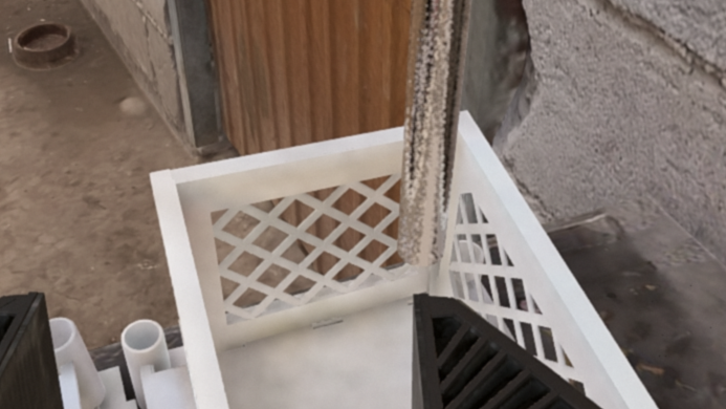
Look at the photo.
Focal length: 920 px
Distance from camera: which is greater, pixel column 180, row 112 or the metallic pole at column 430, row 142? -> pixel column 180, row 112
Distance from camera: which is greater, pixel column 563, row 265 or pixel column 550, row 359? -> pixel column 550, row 359
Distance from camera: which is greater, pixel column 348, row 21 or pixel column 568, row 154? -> pixel column 348, row 21
